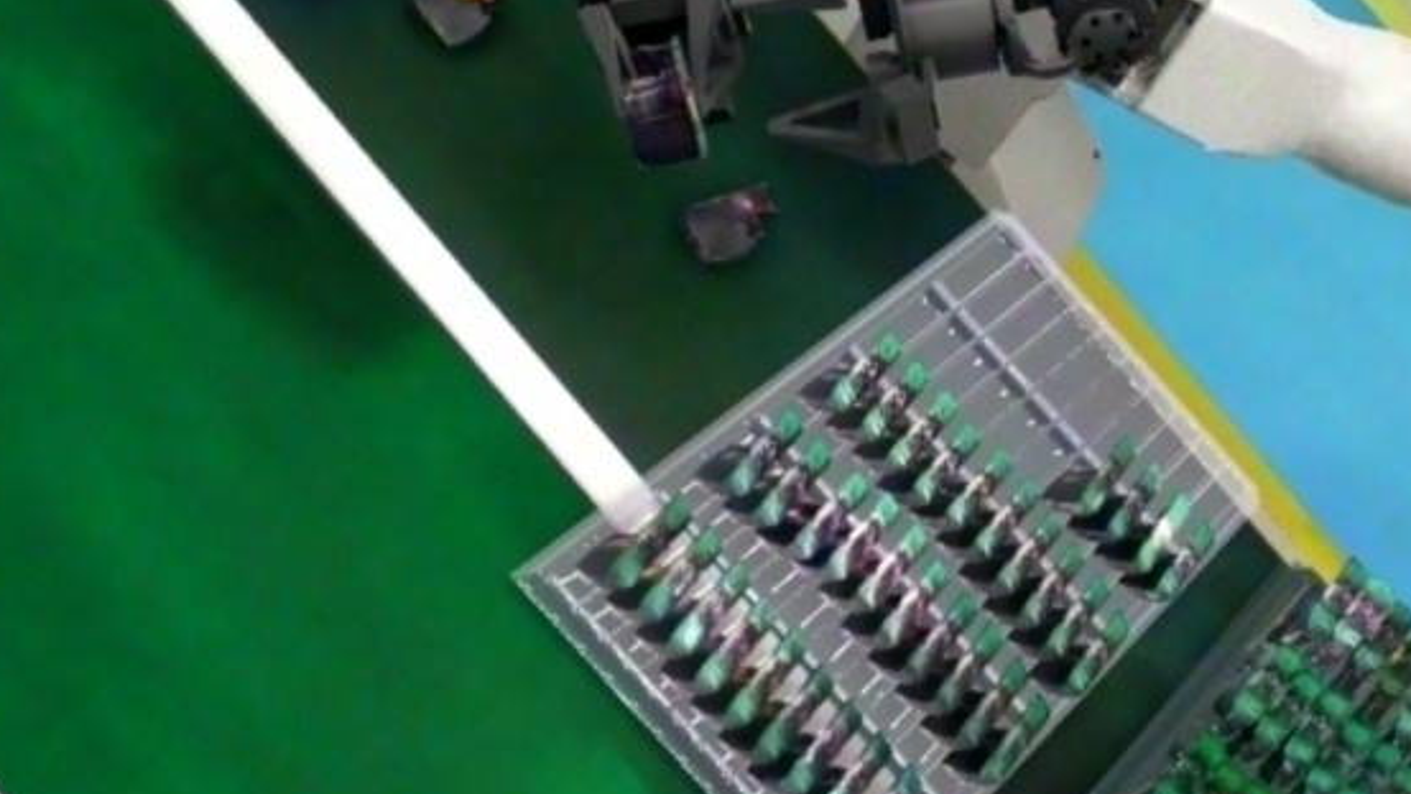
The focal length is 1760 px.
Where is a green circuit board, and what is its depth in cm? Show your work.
Pixel: (914, 667)
Opposite edges: (880, 676), (974, 617)
Apparent size = sqrt((974 - 880)**2 + (676 - 617)**2) = 111 px
Actual size ~ 8.0 cm
Depth = focal length * actual size / apparent size = 1760 * 8.0 / 111 = 126.8 cm
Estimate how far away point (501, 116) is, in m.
1.291
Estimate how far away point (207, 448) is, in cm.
111.2
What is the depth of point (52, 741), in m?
1.011
